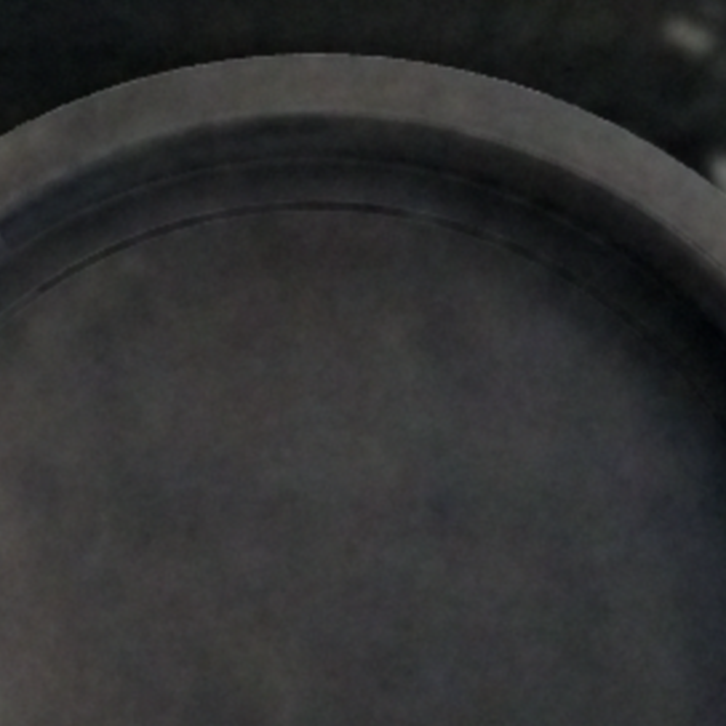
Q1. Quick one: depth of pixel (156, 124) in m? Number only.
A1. 0.096

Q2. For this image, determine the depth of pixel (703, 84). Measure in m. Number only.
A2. 0.158

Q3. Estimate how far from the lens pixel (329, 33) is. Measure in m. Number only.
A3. 0.156

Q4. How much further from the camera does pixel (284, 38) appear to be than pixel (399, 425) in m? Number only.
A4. 0.053

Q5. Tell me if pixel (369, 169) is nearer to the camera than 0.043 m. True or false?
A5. False.

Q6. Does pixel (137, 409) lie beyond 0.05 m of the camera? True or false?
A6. True.

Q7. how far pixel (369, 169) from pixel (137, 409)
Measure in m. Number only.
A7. 0.018

